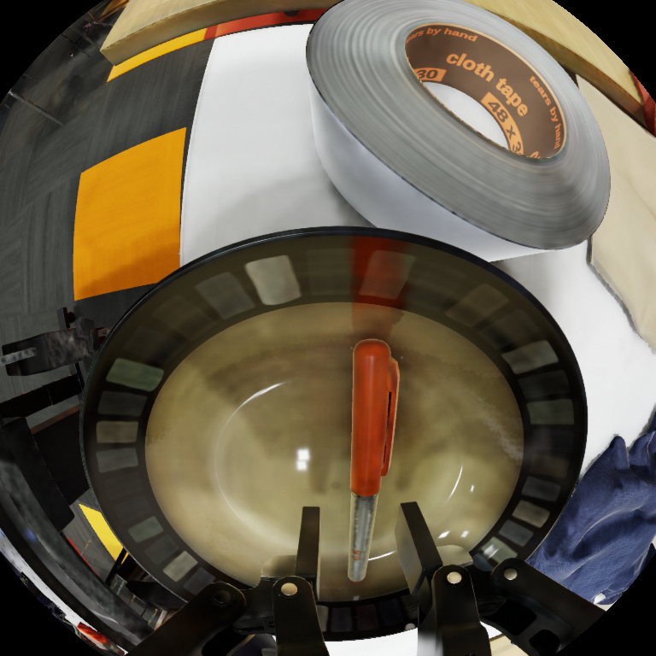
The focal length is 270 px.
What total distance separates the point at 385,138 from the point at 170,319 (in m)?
0.08

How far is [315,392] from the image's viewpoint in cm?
10.7

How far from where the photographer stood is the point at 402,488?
0.373 feet

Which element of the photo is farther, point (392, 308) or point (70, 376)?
point (70, 376)

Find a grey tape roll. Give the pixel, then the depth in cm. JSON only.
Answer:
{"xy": [427, 146], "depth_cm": 6.6}

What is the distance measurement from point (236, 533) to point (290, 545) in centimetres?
3.1

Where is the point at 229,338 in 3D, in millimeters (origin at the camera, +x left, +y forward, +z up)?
(33, 86, -4)

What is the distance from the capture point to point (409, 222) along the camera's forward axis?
9.1 centimetres

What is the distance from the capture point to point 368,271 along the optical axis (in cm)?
6.9

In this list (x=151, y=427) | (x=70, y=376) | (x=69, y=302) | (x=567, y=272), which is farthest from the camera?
(x=69, y=302)

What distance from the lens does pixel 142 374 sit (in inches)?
2.96

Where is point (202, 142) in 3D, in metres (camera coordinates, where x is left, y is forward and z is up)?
(0.066, 0.110, 0.097)

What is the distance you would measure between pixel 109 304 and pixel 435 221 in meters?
1.17

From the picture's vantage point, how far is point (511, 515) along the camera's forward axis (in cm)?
8.9

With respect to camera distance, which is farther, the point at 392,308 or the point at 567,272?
the point at 567,272

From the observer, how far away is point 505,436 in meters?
0.10

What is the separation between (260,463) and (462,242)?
4.85 inches

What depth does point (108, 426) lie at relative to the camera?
0.237 feet
